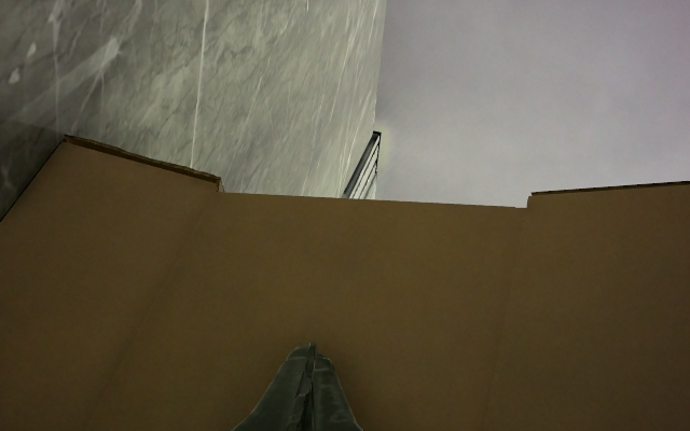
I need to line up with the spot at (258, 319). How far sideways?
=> left: 14 mm
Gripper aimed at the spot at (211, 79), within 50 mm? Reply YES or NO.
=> NO
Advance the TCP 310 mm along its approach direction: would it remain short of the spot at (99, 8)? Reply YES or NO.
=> NO
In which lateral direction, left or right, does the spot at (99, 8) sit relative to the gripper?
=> left
